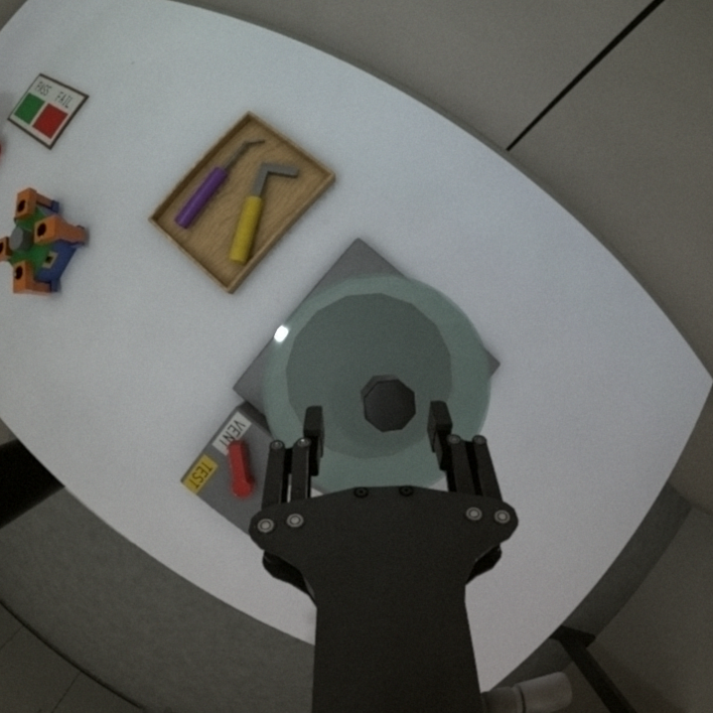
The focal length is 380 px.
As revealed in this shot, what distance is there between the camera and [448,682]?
6.7cm

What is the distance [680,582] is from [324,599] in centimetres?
203.3

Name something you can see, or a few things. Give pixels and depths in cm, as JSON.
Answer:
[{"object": "housing", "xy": [25, 204], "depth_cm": 26.8}, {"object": "card", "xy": [47, 125], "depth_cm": 30.7}, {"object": "pick", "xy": [202, 199], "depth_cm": 31.5}, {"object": "hex key", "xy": [234, 255], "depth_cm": 31.5}]

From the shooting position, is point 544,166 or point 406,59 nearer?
point 406,59

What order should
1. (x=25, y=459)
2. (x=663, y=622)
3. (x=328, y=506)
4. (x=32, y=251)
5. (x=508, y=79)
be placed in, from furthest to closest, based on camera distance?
(x=663, y=622)
(x=25, y=459)
(x=32, y=251)
(x=508, y=79)
(x=328, y=506)

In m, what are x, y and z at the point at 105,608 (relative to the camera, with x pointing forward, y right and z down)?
(1.116, -1.091, 1.100)

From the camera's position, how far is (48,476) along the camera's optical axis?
49.3 cm

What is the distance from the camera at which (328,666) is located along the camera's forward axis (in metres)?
0.073

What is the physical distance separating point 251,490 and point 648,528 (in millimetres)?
1816

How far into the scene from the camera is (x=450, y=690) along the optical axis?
6.5 centimetres

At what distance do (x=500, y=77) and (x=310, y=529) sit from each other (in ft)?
1.207

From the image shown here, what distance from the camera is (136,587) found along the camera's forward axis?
111.4cm

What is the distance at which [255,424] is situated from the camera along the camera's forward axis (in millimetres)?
311

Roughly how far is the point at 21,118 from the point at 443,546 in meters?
0.671

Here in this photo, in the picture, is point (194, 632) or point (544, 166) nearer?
point (544, 166)

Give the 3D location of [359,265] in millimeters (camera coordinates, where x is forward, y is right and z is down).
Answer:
(334, 3, -82)

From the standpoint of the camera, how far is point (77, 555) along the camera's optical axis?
1094 mm

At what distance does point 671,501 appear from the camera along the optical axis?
3.977ft
